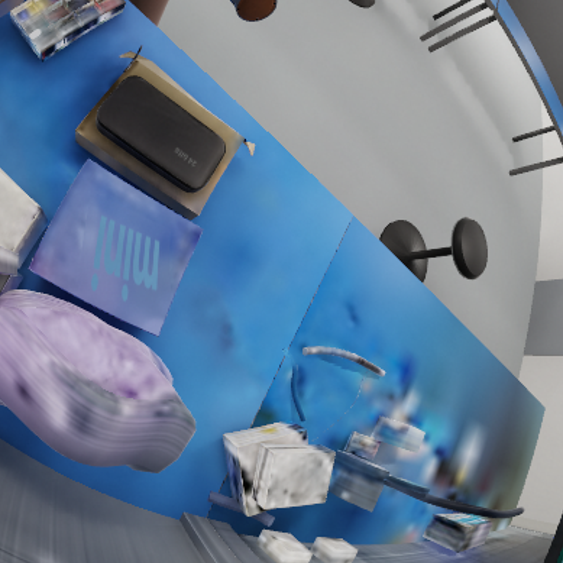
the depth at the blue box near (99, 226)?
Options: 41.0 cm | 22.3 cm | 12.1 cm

41.0 cm

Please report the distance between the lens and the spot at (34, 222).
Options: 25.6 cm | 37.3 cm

37.3 cm

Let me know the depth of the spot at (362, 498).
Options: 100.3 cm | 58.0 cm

58.0 cm

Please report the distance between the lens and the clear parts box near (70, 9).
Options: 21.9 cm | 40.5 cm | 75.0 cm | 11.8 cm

40.5 cm

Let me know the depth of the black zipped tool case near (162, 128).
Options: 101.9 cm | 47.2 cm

47.2 cm

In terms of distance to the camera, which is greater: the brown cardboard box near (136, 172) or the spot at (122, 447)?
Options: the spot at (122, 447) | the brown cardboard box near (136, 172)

the brown cardboard box near (136, 172)

